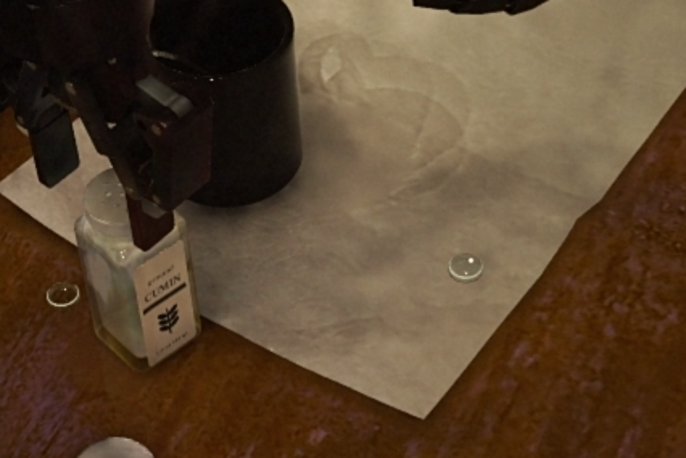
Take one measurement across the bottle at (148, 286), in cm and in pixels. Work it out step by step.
Real size ≈ 5.5 cm
Endpoints: (88, 296), (194, 279)
Size in pixels = √((194 - 88)² + (296 - 279)²) = 107 px
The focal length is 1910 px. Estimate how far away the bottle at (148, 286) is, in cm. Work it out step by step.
Depth = focal length × real size / size in pixels = 1910 × 5.5 / 107 = 98.2 cm
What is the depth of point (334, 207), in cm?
103.7
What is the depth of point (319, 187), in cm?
104.8
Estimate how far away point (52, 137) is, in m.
0.908
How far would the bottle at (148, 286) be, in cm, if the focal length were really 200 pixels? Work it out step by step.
Depth = focal length × real size / size in pixels = 200 × 5.5 / 107 = 10.3 cm
